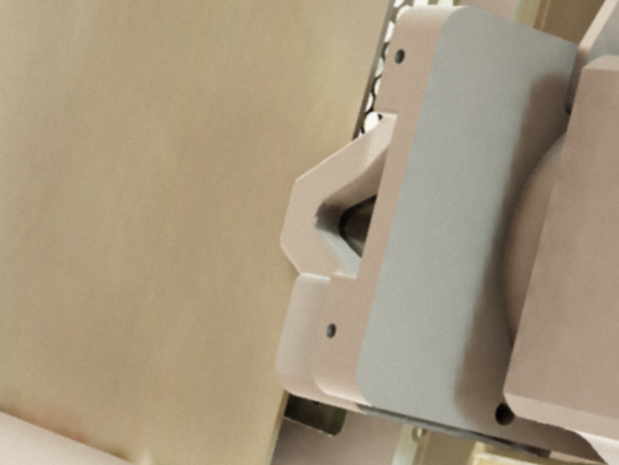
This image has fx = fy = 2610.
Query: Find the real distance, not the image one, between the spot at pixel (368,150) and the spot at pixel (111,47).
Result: 4.7 in
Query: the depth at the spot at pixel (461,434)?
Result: 16.7 in
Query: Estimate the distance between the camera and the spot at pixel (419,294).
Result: 16.2 in
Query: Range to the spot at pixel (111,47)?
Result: 23.2 in
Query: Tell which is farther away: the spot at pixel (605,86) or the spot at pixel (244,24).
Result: The spot at pixel (244,24)
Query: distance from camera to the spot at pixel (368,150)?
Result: 19.2 in
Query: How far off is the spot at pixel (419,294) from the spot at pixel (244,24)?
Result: 6.1 in
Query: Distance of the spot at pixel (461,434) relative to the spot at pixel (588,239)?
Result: 2.0 in
